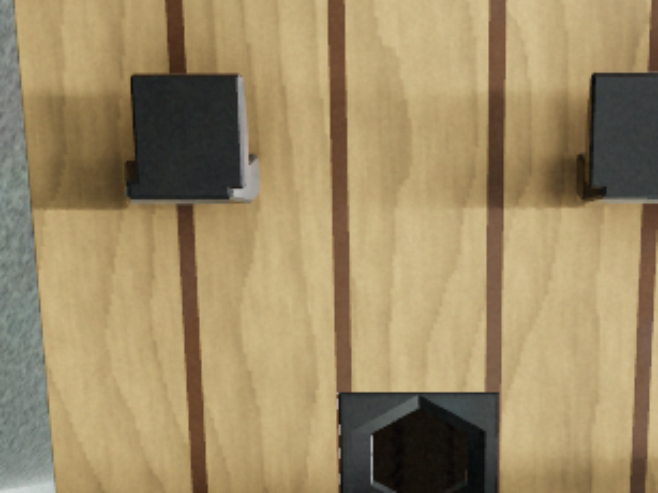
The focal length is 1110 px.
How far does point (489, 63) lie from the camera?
0.335 ft

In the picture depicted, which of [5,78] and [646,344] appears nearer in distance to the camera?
[646,344]

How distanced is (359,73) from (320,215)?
0.55 inches

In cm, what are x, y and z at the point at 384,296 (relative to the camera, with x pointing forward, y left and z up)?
(10.8, -0.5, -0.5)

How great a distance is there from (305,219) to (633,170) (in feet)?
0.10

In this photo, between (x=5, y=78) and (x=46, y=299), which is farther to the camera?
(x=5, y=78)

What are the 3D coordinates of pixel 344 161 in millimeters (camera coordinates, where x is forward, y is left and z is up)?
(105, -1, 8)

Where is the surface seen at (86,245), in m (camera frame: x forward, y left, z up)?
(0.109, 0.023, 0.000)

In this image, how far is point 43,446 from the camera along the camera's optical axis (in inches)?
20.59

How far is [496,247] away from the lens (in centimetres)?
10.6

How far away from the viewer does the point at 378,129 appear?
104 mm

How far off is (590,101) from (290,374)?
0.131 feet

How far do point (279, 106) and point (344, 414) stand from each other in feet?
0.10

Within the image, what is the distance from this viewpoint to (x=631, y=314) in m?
0.11

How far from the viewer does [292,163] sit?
0.347 feet

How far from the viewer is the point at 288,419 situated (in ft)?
0.37

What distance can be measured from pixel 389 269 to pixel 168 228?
0.02 meters

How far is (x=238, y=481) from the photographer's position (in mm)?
114

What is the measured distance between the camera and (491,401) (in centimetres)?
11.0
